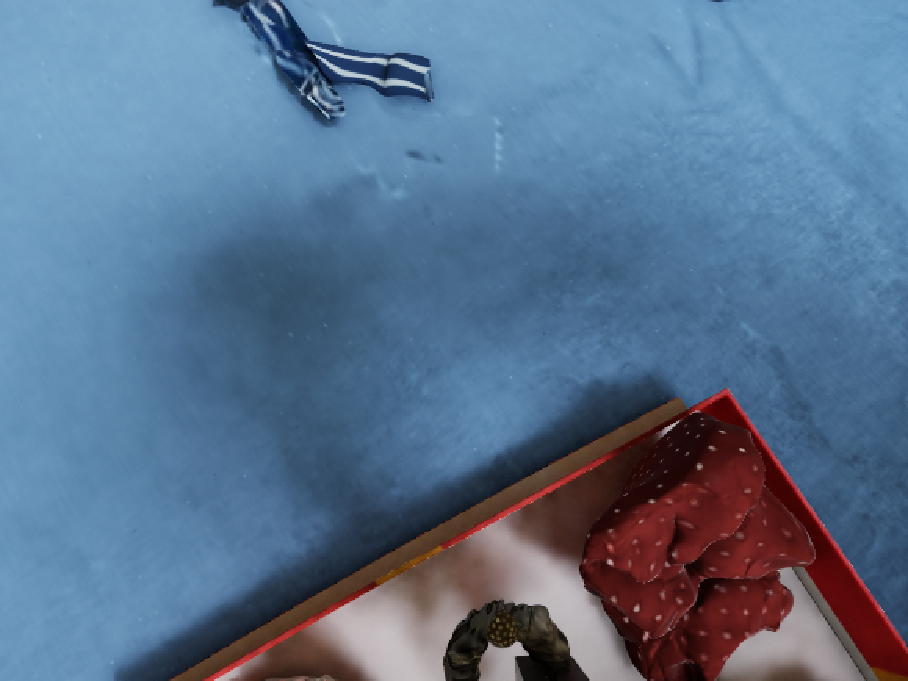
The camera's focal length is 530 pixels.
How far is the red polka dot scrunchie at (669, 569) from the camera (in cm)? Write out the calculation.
Actual size ≈ 7.6 cm
Edges: (612, 621), (771, 491)
Apparent size = √((771 − 612)² + (621 − 491)²) = 205 px
Depth = focal length × actual size / apparent size = 530 × 7.6 / 205 = 19.6 cm
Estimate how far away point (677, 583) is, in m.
0.183
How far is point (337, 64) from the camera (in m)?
0.282
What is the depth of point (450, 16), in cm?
30.6
